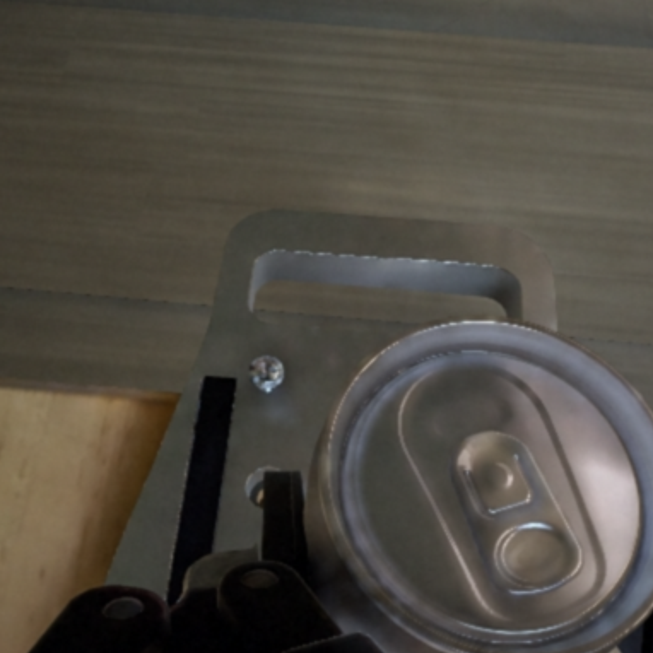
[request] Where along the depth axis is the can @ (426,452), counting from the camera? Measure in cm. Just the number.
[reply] 12.3
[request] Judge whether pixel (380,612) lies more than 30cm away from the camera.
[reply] no
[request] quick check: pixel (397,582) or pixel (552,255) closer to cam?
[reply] pixel (397,582)
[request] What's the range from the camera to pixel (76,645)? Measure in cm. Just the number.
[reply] 10.3
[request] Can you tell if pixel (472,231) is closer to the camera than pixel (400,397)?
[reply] no
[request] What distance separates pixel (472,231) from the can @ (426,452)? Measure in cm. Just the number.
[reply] 21.8
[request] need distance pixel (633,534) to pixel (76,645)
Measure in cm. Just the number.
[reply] 7.5
